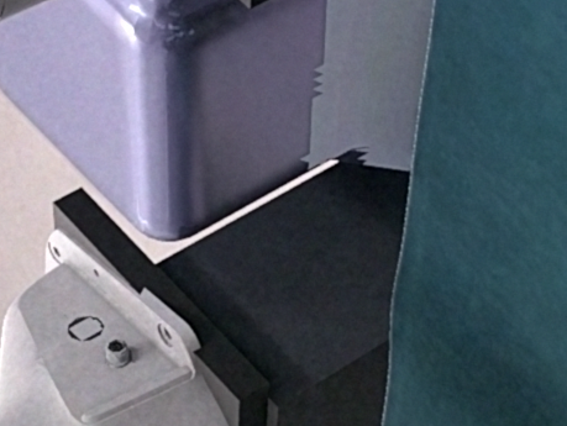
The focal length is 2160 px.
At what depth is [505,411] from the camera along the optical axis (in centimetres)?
110.5

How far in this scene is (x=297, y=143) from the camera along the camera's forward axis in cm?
132.5

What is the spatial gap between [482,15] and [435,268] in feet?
0.60

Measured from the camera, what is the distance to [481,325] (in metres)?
1.08

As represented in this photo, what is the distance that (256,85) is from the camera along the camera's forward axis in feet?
4.13

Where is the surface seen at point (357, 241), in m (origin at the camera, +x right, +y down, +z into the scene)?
(0.049, 0.019, 1.440)

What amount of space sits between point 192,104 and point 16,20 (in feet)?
0.48

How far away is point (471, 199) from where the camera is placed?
3.396 ft

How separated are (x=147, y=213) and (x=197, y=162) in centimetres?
5.1

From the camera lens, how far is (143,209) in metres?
1.30

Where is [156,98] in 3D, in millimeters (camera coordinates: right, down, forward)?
(-71, -65, 1223)

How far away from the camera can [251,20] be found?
1218mm

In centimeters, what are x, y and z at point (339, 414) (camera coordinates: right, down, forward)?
(3.6, 13.1, 140.8)

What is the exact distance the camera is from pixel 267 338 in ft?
4.54

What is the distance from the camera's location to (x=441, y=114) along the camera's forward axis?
1.02 m
